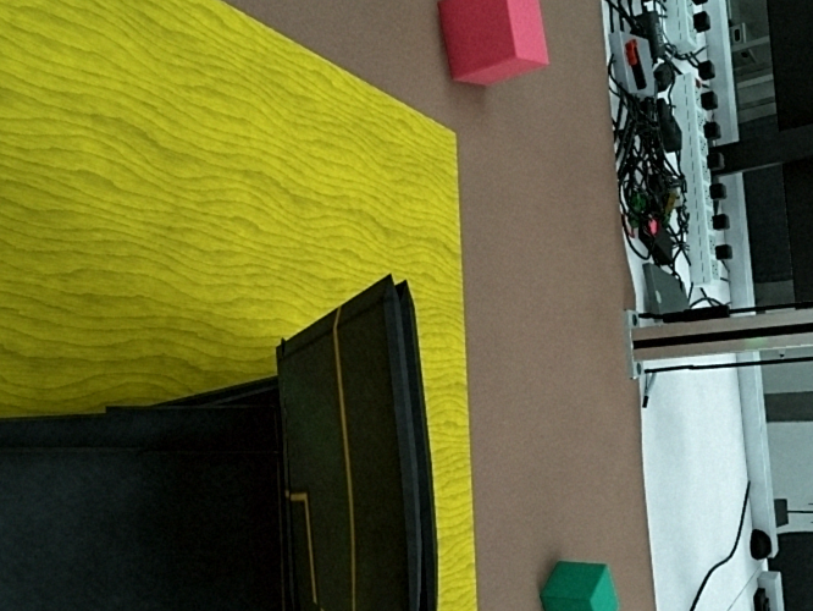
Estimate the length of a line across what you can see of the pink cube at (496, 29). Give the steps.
Physical size: about 8.4 cm
Endpoints: (444, 39), (541, 21)
Apparent size = sqrt((541 - 444)^2 + (39 - 21)^2) = 99 px
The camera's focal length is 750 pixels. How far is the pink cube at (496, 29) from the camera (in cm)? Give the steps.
Depth = focal length * physical size / apparent size = 750 * 8.4 / 99 = 63.6 cm
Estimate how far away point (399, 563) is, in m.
0.16
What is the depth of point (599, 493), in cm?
81.1
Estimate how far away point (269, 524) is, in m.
0.28
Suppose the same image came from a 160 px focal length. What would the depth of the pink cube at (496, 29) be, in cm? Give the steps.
Depth = focal length * physical size / apparent size = 160 * 8.4 / 99 = 13.6 cm
